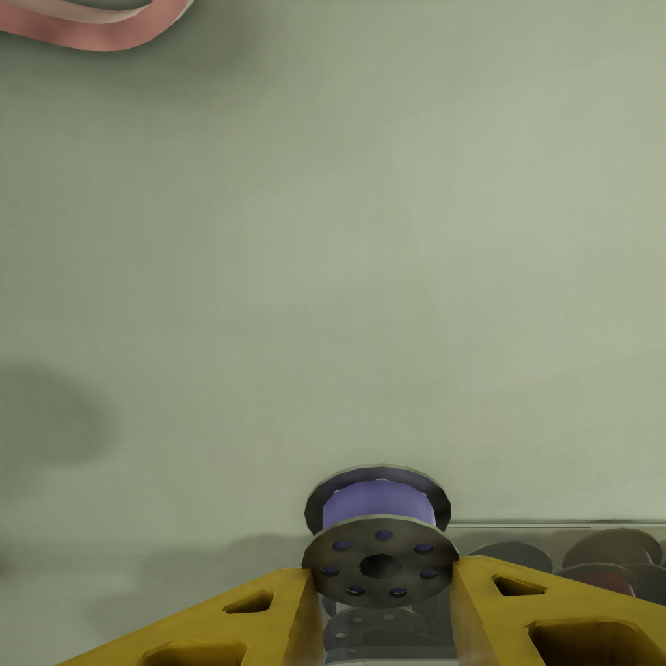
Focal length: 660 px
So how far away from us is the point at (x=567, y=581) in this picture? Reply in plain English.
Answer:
From where the picture was taken, the point at (x=567, y=581) is about 0.078 m away.
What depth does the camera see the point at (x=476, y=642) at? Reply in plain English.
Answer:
The point at (x=476, y=642) has a depth from the camera of 0.075 m.
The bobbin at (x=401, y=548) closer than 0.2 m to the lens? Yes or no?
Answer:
Yes.
